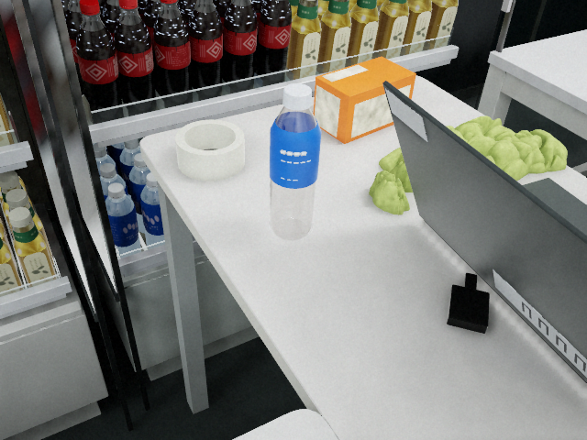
Input: What's the 3D distance the black laptop at pixel 459,204 to the clear water bottle at pixel 291,197? Answer in a sentence.
Output: The distance from the black laptop at pixel 459,204 to the clear water bottle at pixel 291,197 is 20 cm.
Input: Looking at this photo, what's the depth of pixel 442,54? Answer in a sentence.
Output: The photo places pixel 442,54 at a depth of 133 cm.
Input: Let me know the depth of the clear water bottle at pixel 291,197. Answer in a sentence.
Output: The estimated depth of the clear water bottle at pixel 291,197 from the camera is 70 cm.
Input: Say the depth of the black laptop at pixel 459,204. Answer in a sentence.
Output: Along the camera's viewing axis, the black laptop at pixel 459,204 is 62 cm out.
Input: Please tell me the depth of the white tape roll at pixel 204,169 as seen from the camera. Answer in a sentence.
Output: The estimated depth of the white tape roll at pixel 204,169 from the camera is 84 cm.
Input: Tell me how far into the scene pixel 564,306 sits, measured from the camera. Answer in a sentence.
Output: Measured from the camera, pixel 564,306 is 52 cm away.
